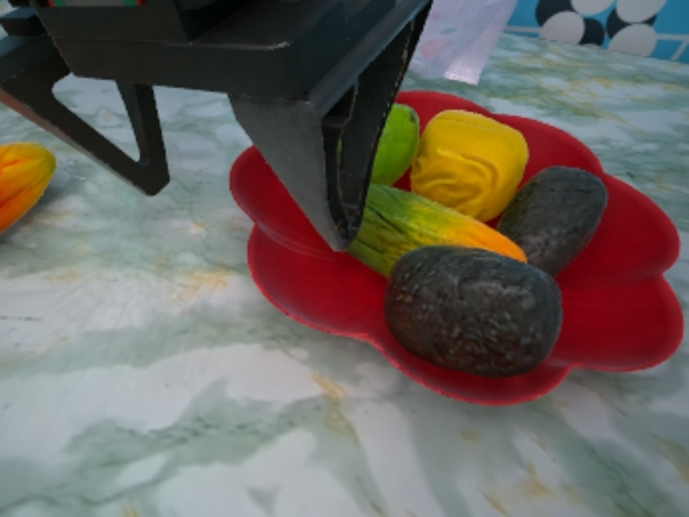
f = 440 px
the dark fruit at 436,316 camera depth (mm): 197
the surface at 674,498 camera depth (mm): 211
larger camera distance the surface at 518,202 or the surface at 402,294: surface at 518,202
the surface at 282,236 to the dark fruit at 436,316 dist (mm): 108
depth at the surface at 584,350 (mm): 229
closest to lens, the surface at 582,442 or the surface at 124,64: surface at 124,64
